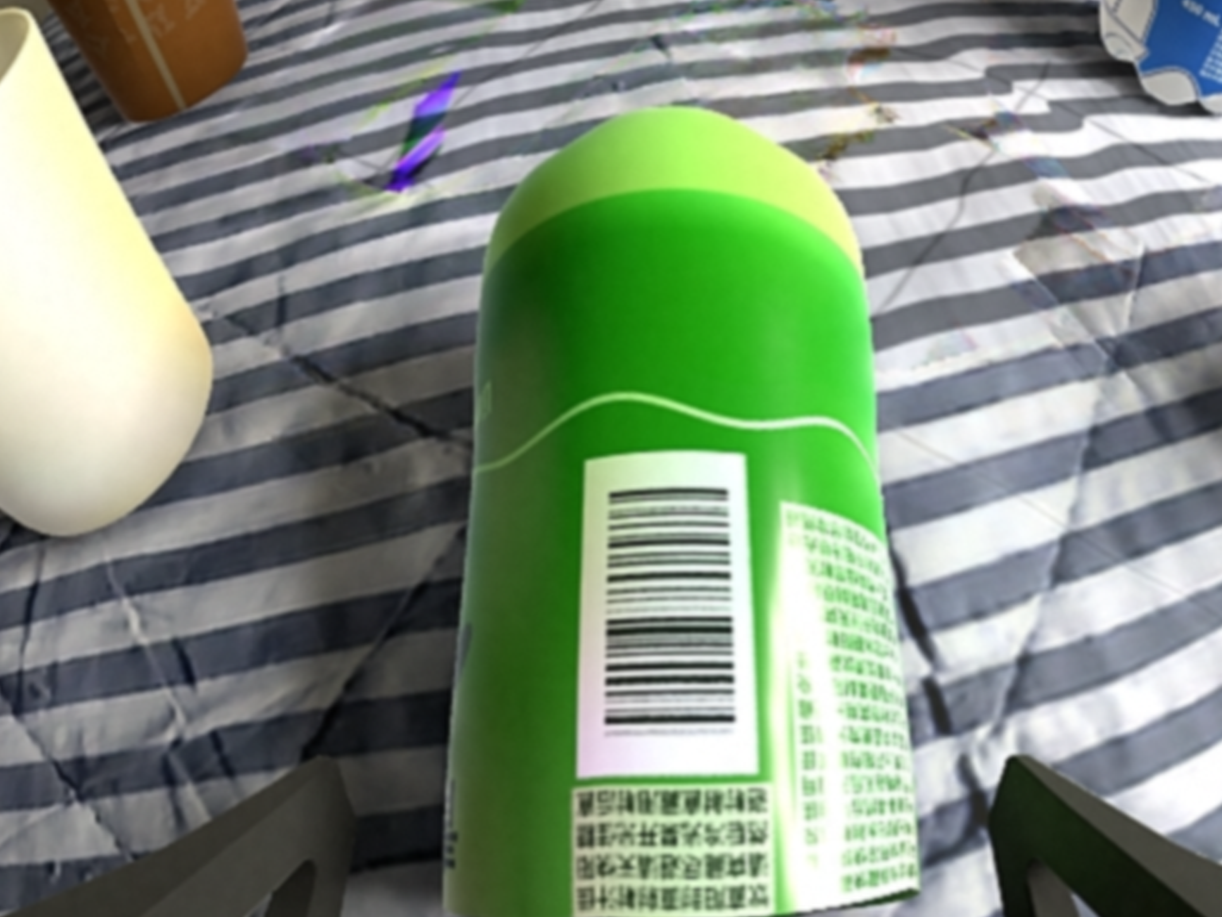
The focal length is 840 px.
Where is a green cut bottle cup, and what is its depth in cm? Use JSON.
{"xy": [680, 460], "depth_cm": 9.4}
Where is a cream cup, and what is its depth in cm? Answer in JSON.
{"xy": [79, 341], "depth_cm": 12.5}
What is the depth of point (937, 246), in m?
0.20
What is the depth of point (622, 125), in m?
0.12
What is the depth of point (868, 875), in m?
0.08
